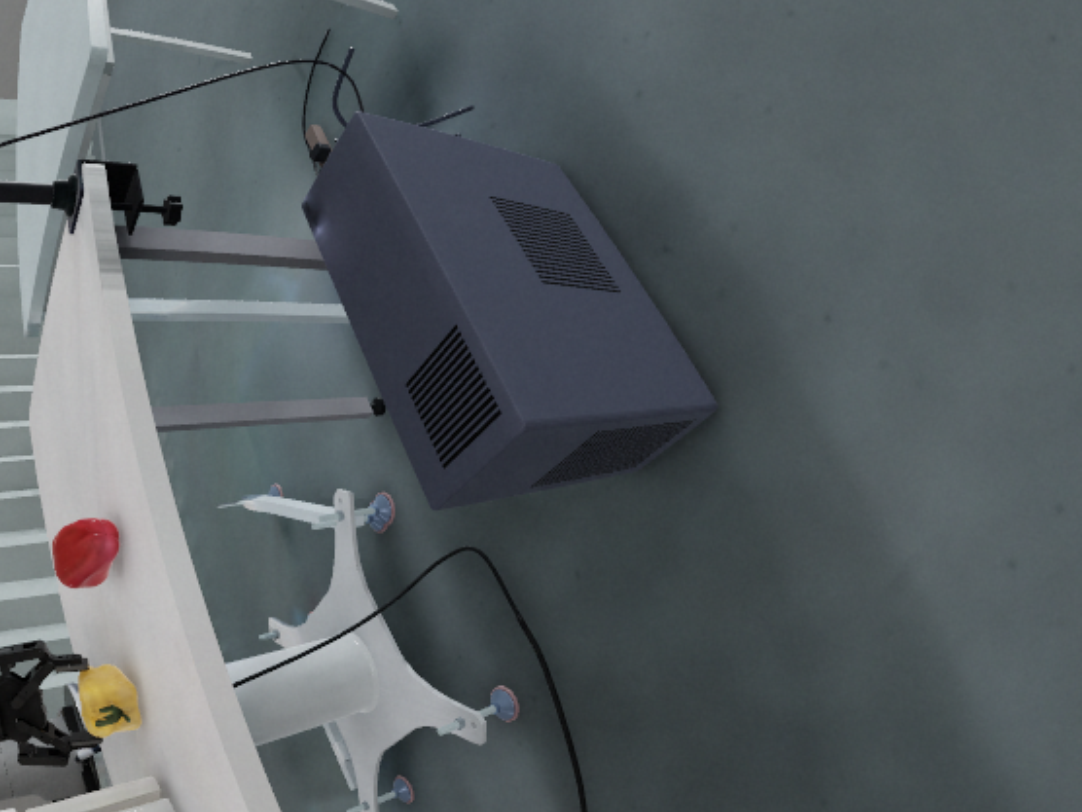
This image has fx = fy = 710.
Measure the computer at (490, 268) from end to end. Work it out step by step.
Real span ≈ 53.0 cm
Opposite edges: (428, 128), (585, 482)
Apparent span = √((585 - 428)² + (482 - 128)²) = 387 px
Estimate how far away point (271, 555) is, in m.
2.03
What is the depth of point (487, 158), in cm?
100.3
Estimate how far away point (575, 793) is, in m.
1.19
